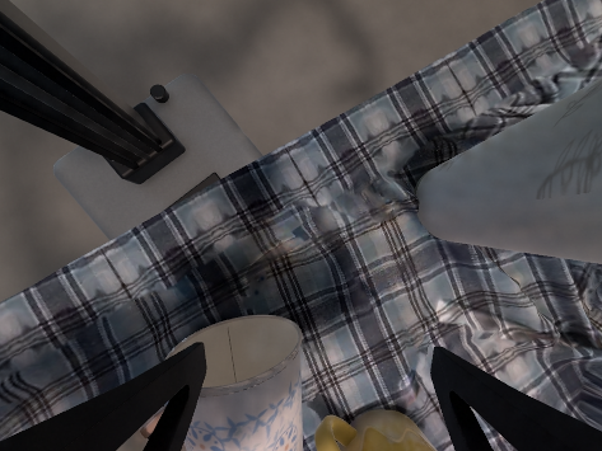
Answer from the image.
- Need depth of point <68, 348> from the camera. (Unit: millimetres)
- around 216 millimetres
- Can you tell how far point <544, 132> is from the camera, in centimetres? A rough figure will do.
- around 11 centimetres
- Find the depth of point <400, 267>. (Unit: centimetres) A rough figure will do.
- around 24 centimetres
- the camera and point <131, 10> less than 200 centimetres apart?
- yes
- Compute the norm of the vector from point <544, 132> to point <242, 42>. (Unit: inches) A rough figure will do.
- around 44 inches
